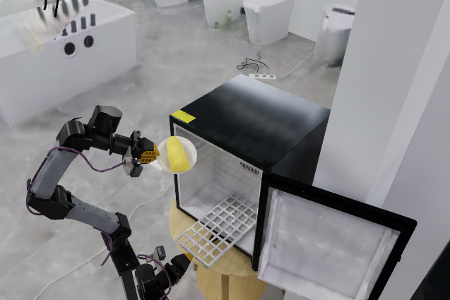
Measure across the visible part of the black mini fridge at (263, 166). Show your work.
True span ≈ 82.0 cm
Edges: (190, 103), (389, 276)
Span in pixels = √((389 − 190)² + (276 − 103)²) = 264 px
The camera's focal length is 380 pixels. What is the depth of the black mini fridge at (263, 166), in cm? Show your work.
Distance from the camera = focal length × true span ÷ span in pixels = 380 × 82.0 ÷ 264 = 118.0 cm
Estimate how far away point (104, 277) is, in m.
2.110
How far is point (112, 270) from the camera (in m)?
2.142
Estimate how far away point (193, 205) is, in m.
1.535
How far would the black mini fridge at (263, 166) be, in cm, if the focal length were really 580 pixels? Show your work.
Distance from the camera = focal length × true span ÷ span in pixels = 580 × 82.0 ÷ 264 = 180.2 cm
